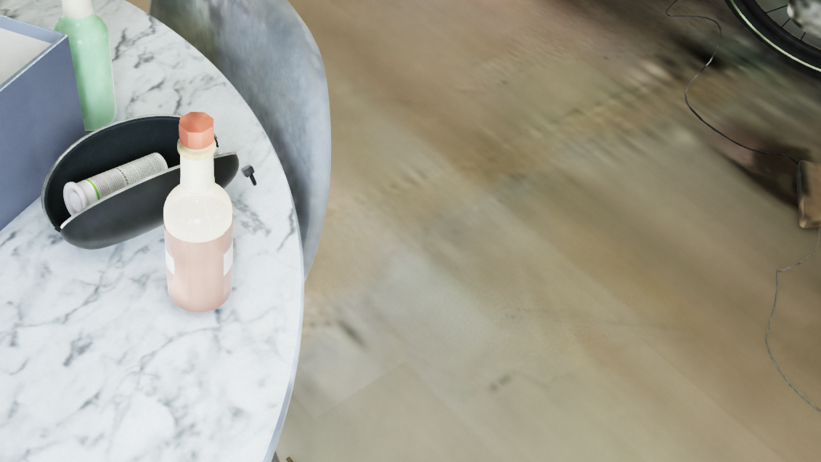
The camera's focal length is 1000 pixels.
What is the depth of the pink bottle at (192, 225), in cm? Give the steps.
Physical span ≈ 4.9 cm
Edge pixels: (164, 225), (232, 225)
Span in the image = 232 − 164 = 68 px
Depth = focal length × physical span ÷ span in the image = 1000 × 4.9 ÷ 68 = 72.1 cm
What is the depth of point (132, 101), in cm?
96.1
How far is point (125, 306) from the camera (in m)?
0.773
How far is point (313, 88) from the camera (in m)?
0.949
